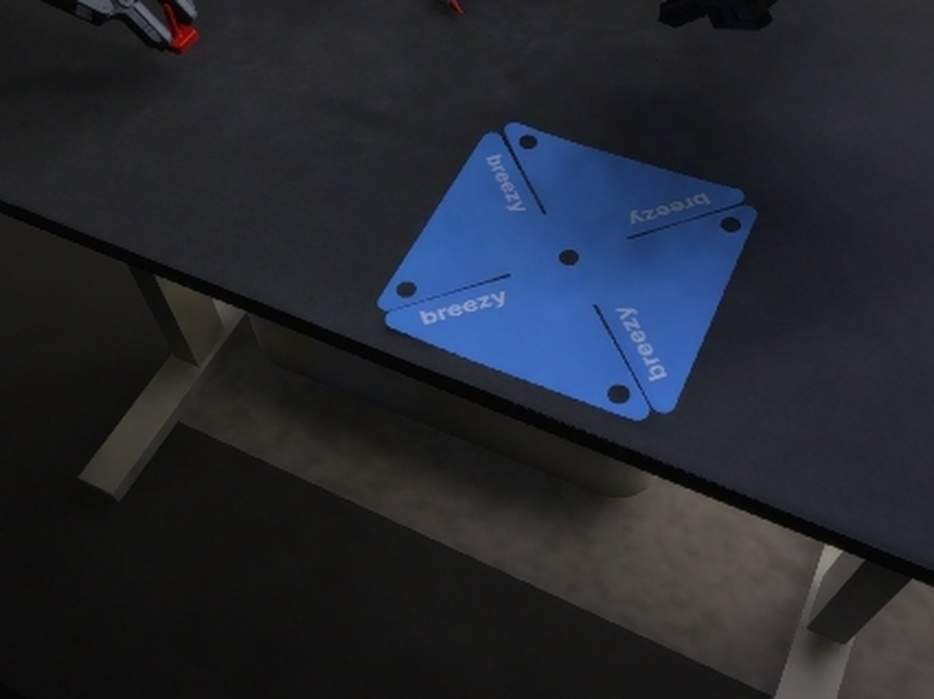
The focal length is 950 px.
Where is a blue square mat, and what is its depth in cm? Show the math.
Pixel: (496, 329)
Endpoints: (434, 211), (712, 315)
Size in the image = √((712 - 434)² + (315 - 211)²) = 297 px
Real size ≈ 20.9 cm
Depth = focal length × real size / size in the image = 950 × 20.9 / 297 = 66.9 cm
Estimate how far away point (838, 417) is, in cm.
58.0
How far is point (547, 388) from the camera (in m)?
0.61
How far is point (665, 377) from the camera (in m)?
0.60
